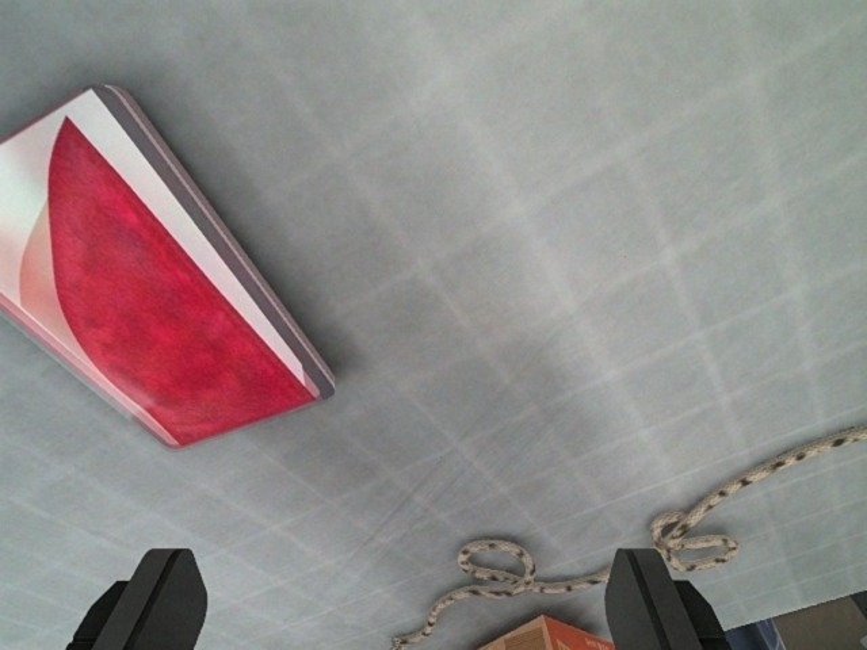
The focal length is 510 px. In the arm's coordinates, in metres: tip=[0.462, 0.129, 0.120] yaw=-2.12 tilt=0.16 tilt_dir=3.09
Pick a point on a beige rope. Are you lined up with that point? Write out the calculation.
Beige rope: pixel (833, 440)
Where the gripper would land: (397, 290)
Error right in the picture ≈ 0.220 m
Error up in the picture ≈ -0.100 m
Picture right, in the arm's axes = (cos(yaw), sin(yaw)) = (cos(-2.12), sin(-2.12)) = (-0.522, -0.853)
Picture up, in the arm's axes = (-sin(yaw), cos(yaw)) = (0.853, -0.522)
Move = error right × picture right + error up × picture up = 0.220 × (-0.522, -0.853) + (-0.100) × (0.853, -0.522) = (-0.200, -0.135) m
Goal = tip + move = (0.462, 0.129) + (-0.200, -0.135) = (0.262, -0.006) m
Distance to move = √((-0.200)² + (-0.135)²) = 0.241 m
Lined up (within 0.02 m)? 0.241 ≥ 0.02, so no
